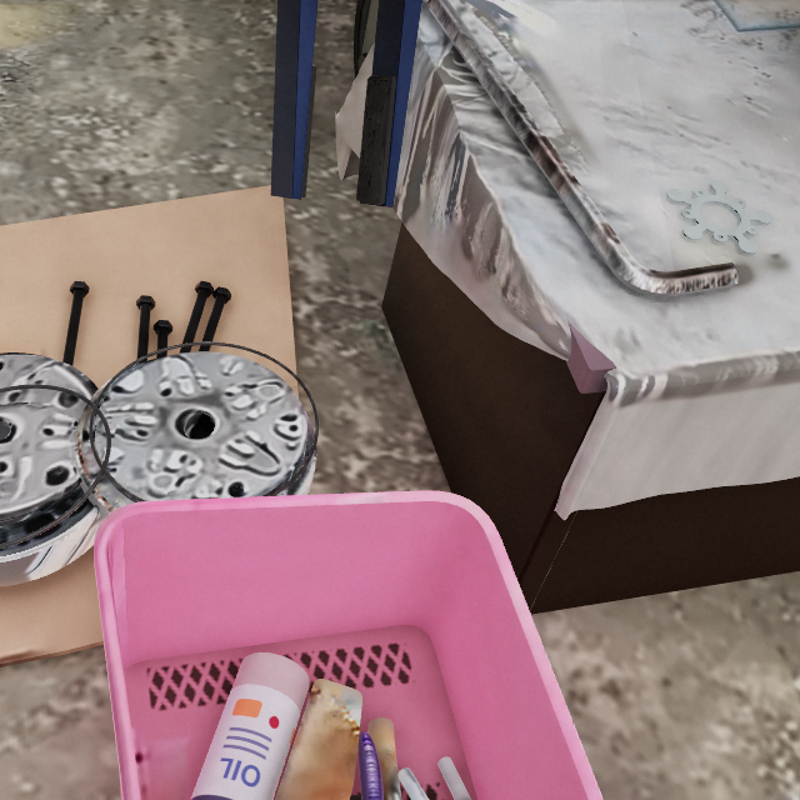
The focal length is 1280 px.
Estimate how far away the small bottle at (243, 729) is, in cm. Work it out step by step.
Actual span ≈ 3.9 cm
Edges: (218, 721), (289, 745)
Span in pixels = √((289 − 218)² + (745 − 721)²) = 75 px
Depth = focal length × actual span / span in pixels = 1280 × 3.9 / 75 = 66.6 cm
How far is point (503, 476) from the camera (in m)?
0.73
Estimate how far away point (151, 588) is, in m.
0.66
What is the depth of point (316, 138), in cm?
103.9
